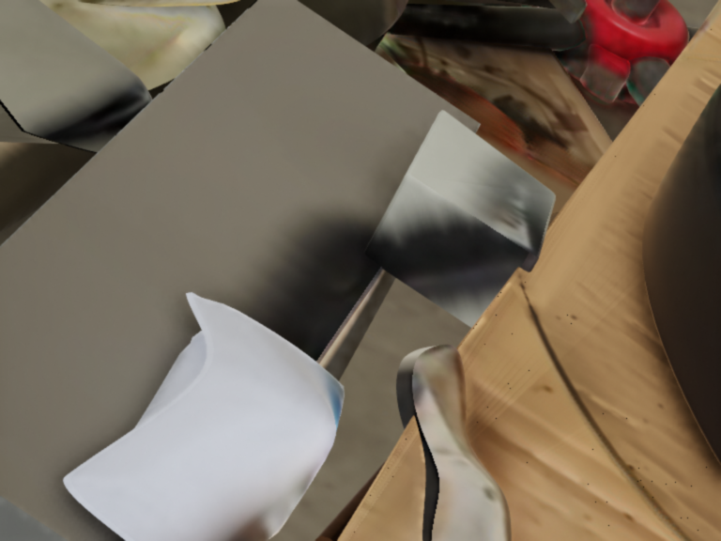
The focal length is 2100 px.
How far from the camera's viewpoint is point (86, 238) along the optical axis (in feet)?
2.113

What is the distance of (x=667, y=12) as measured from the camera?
1785 millimetres

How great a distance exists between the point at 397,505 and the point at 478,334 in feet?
0.295

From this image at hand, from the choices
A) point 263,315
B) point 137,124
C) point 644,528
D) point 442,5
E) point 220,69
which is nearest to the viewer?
point 644,528

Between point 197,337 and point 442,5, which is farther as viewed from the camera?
point 442,5

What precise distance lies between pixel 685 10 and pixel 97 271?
1.378 meters

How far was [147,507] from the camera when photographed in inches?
21.38

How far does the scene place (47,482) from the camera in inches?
22.00

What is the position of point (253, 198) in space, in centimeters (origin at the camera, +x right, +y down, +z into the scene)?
(-3.5, -2.4, 69.6)

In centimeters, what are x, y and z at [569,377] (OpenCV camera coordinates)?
(6.4, 3.3, 64.0)

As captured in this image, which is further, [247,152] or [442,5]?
[442,5]

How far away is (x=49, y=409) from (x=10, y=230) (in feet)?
2.407

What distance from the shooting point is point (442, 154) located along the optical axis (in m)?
0.695

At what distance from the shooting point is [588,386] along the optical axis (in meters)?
0.640

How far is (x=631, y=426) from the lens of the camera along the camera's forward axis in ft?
2.078

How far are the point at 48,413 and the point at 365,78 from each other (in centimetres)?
24.9

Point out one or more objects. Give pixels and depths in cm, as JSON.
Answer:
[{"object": "white curved sheet", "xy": [196, 432], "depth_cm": 55.8}]

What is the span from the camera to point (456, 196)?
67.9 cm
